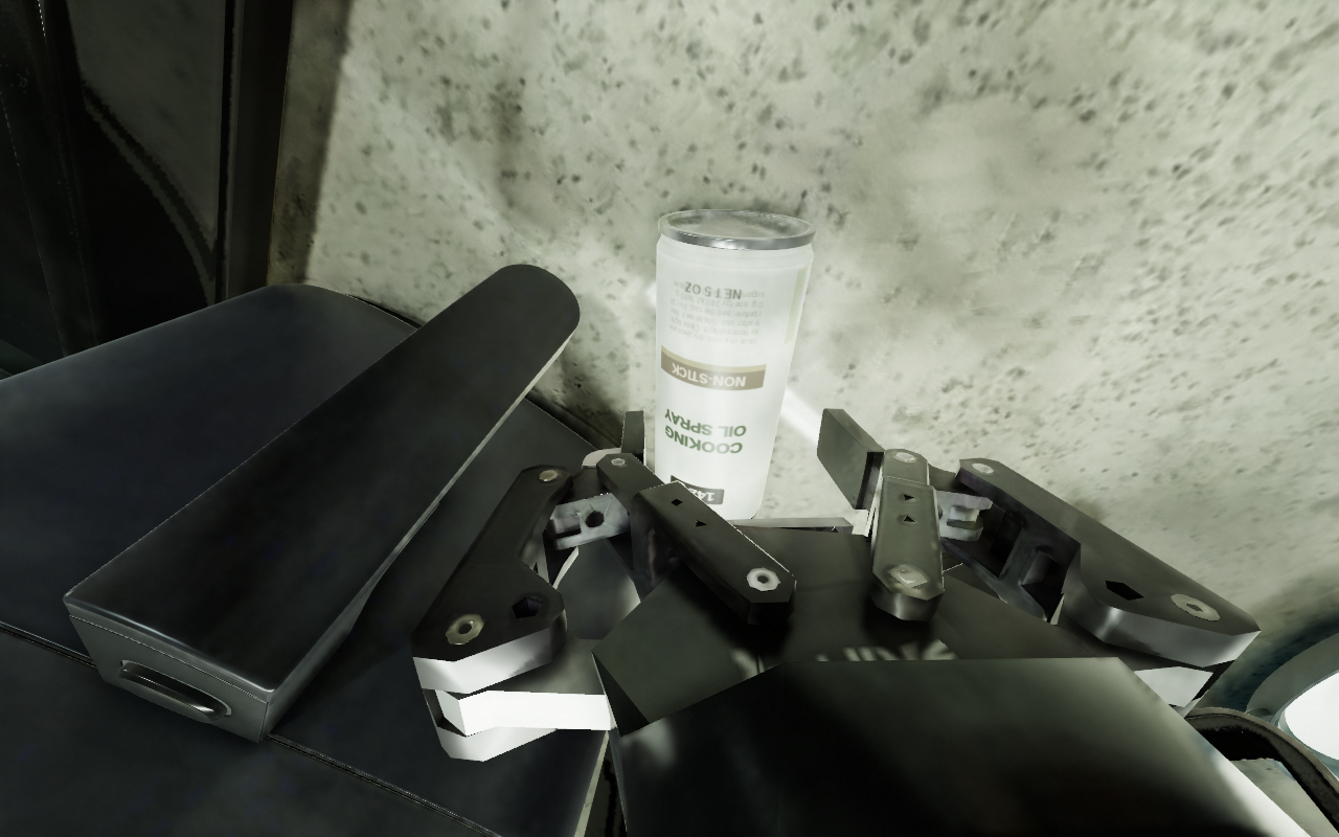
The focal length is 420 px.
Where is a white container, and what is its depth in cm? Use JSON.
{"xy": [738, 273], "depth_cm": 12.3}
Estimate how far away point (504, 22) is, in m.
0.143
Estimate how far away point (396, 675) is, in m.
0.118
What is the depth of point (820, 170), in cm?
14.9
